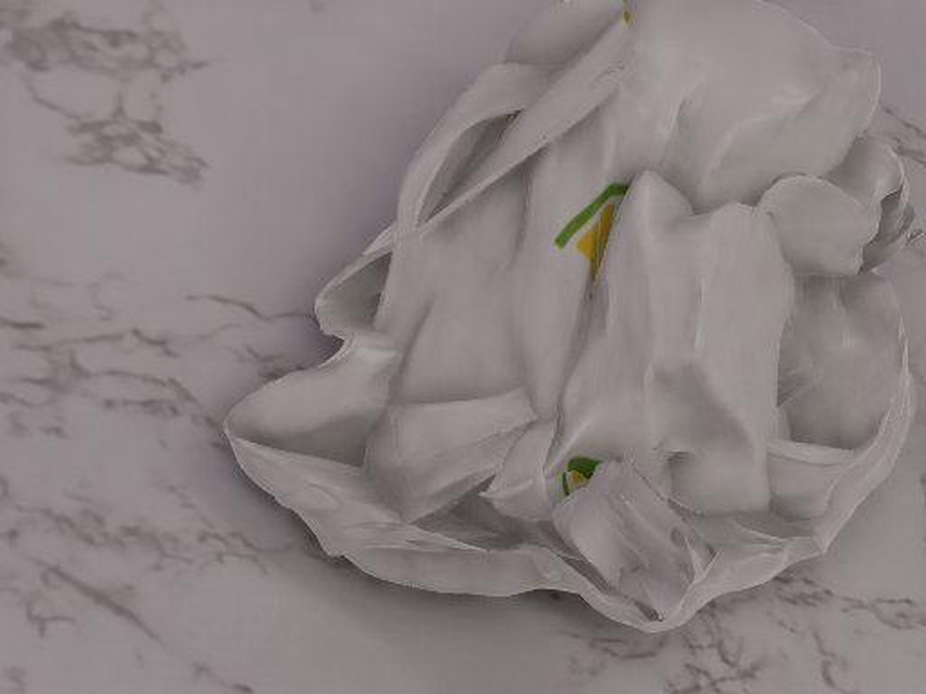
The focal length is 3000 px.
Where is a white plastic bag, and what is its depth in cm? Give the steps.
Pixel: (556, 396)
Opposite edges: (450, 592), (844, 48)
Size in the image = √((844 − 450)² + (592 − 48)²) = 672 px
True size ≈ 20.8 cm
Distance = focal length × true size / size in the image = 3000 × 20.8 / 672 = 92.9 cm
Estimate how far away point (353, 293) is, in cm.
98.0
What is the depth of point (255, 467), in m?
0.95
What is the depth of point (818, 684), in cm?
95.4
